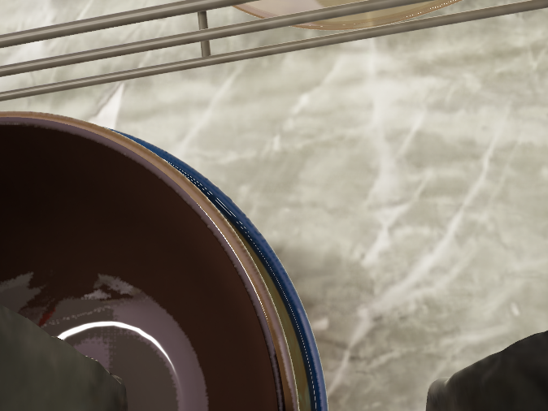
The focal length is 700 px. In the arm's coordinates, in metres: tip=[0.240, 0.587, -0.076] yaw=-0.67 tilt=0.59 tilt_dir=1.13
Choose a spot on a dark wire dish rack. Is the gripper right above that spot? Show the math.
Dark wire dish rack: at (36, 90)
Spot straight below the gripper: (290, 364)
Error right in the picture ≈ -0.085 m
Error up in the picture ≈ 0.080 m
Picture right, in the arm's axes = (cos(yaw), sin(yaw)) = (cos(-0.67), sin(-0.67)) = (0.784, -0.621)
Picture up, in the arm's axes = (-sin(yaw), cos(yaw)) = (0.621, 0.784)
Move = error right × picture right + error up × picture up = -0.085 × (0.784, -0.621) + 0.080 × (0.621, 0.784) = (-0.017, 0.116) m
Goal = tip + move = (0.240, 0.587) + (-0.017, 0.116) = (0.223, 0.703) m
Distance to move = √((-0.017)² + 0.116²) = 0.117 m
Lined up (within 0.02 m)? 0.117 ≥ 0.02, so no
